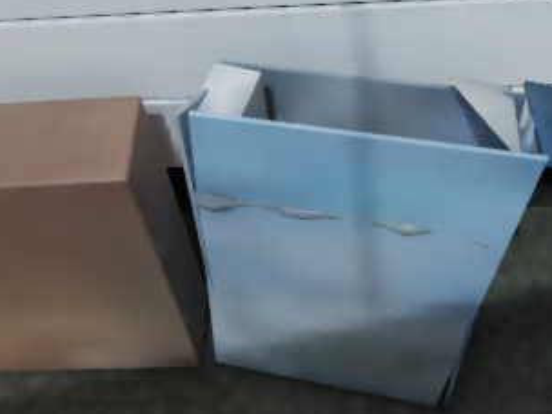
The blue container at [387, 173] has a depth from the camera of 380 millimetres.
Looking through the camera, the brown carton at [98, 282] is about 538 millimetres away.
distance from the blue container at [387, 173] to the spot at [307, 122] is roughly 98 millimetres
